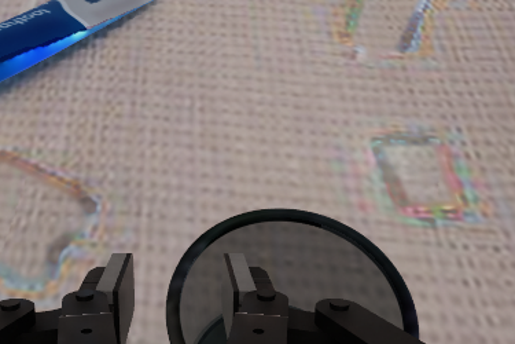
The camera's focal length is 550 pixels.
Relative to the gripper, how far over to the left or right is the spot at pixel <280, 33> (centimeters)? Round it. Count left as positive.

-7

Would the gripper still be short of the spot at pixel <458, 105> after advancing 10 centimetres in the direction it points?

yep

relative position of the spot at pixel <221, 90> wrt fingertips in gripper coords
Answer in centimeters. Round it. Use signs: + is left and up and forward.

(-3, 6, 22)

